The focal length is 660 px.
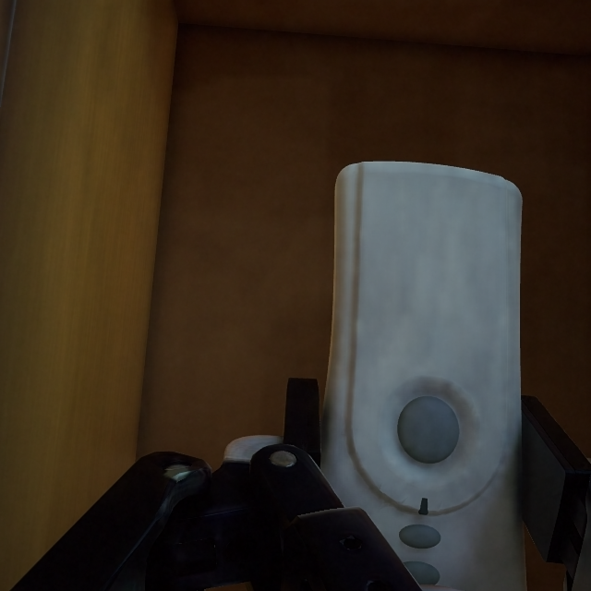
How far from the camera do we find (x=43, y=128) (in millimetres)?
146

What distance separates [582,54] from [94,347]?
0.869ft

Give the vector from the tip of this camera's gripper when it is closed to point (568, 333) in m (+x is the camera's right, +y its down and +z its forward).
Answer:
(0.094, -0.015, 0.125)

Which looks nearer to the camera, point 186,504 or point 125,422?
point 186,504

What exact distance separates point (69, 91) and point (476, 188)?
103 mm

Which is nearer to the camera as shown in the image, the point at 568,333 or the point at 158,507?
the point at 158,507

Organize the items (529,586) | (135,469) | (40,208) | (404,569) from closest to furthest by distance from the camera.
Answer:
(404,569) < (135,469) < (40,208) < (529,586)

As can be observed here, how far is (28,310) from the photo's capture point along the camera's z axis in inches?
5.67

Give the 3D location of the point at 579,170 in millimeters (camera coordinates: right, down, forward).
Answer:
(132, -58, 308)

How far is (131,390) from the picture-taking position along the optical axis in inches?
10.26

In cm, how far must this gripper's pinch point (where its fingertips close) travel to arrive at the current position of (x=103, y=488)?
11.4

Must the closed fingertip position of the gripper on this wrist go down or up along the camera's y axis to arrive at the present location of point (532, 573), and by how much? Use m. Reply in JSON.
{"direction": "down", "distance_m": 0.085}

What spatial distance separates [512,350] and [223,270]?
16.3cm

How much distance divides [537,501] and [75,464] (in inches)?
4.89

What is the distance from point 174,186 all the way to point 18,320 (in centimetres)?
16.9

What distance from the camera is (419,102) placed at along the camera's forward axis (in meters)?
0.310

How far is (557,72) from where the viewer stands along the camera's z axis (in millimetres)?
316

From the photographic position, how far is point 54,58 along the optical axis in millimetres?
150

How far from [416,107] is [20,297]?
224mm

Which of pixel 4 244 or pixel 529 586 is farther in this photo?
pixel 529 586

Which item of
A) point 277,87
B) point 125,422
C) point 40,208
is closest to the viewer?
point 40,208

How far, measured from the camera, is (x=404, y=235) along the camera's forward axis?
0.517 feet

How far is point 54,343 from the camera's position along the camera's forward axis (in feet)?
0.534

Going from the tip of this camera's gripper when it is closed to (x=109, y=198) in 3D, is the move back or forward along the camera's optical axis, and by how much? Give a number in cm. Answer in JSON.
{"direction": "forward", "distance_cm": 3.8}

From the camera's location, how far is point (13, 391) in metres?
0.139

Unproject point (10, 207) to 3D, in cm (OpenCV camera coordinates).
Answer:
(-5.6, -1.7, 13.1)

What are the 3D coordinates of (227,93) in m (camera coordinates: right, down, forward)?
(-0.032, -0.094, 0.307)
